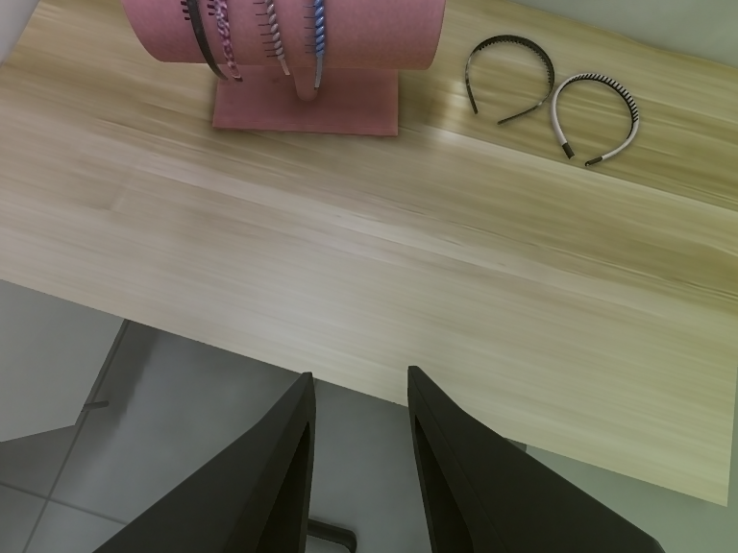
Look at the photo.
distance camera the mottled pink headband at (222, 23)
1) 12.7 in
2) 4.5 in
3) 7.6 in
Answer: 1
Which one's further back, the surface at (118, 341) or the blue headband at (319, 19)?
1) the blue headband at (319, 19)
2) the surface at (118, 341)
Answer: 2
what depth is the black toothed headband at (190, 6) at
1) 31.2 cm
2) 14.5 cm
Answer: 1
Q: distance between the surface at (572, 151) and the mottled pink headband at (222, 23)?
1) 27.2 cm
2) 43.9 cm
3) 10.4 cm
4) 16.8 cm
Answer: 2
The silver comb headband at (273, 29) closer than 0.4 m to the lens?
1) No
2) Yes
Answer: 2
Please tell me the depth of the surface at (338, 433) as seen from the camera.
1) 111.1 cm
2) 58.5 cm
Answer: 1
